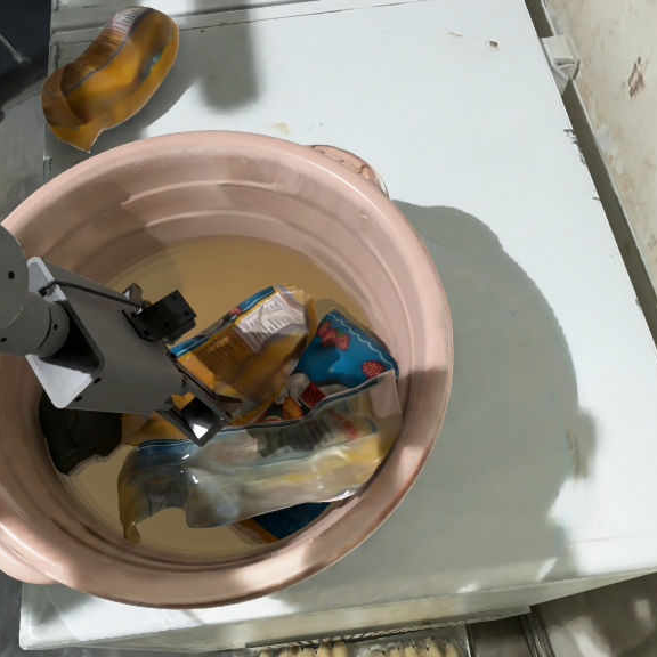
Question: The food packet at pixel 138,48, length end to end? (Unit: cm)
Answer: 20.3 centimeters

